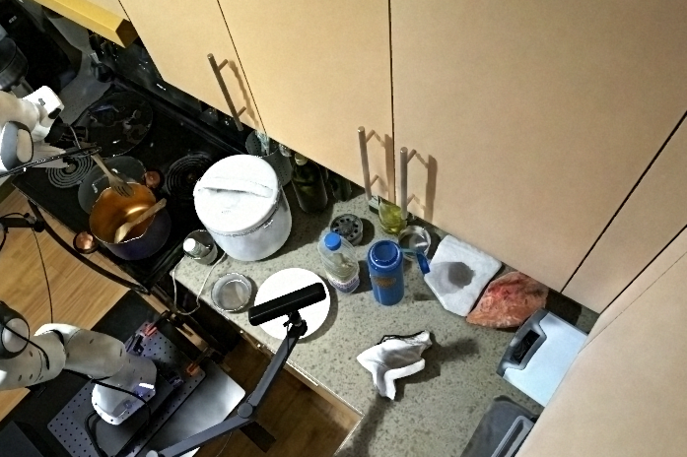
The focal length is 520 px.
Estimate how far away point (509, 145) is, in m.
0.694
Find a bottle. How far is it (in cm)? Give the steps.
Location: (302, 180)
Edges: (295, 191), (323, 182)
Span in the image = sqrt((323 - 295)^2 + (191 - 182)^2) = 29 px
Physical span ≈ 9.0 cm
Depth = focal length * physical span / span in the image = 520 * 9.0 / 29 = 161.4 cm
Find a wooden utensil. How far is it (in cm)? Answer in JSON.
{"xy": [115, 181], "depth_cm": 156.3}
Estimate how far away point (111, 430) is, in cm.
161.7
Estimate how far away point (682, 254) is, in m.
0.537
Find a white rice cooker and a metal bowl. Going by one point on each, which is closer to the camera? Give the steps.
White rice cooker: pixel (253, 204), depth ≈ 150.9 cm
Metal bowl: pixel (235, 290), depth ≈ 167.4 cm
Depths: 150.9 < 167.4
Closer: white rice cooker
